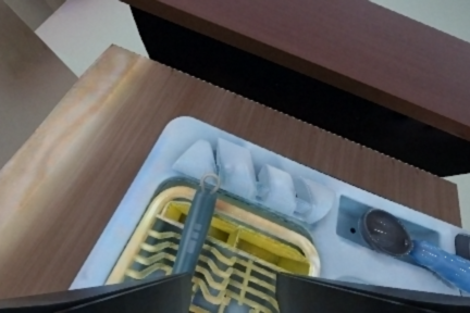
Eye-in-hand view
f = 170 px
Measured from the fingertips, the yellow dish rack at (x=261, y=250) is 4 inches away.
The lateral move that lines the hand up with the point at (x=416, y=279) is 6 inches right.
The lateral shift required before the jaws line up with the point at (x=329, y=276) is 3 inches right.
The range from the camera to the spatula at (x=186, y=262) is 4 inches.
